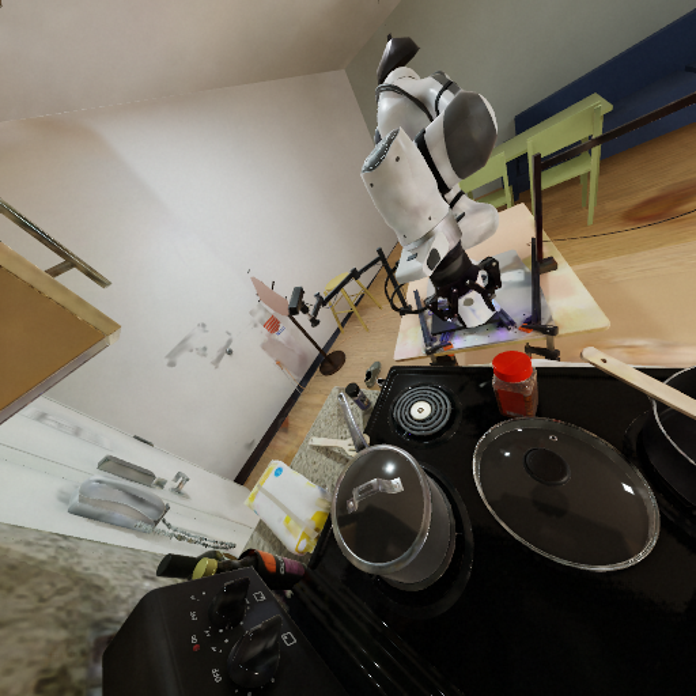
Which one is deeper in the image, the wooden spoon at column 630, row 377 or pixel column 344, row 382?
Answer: pixel column 344, row 382
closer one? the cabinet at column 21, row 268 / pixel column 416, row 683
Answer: the cabinet at column 21, row 268
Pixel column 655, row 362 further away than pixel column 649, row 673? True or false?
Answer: true
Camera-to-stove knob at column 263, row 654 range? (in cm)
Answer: approximately 22.6 centimetres
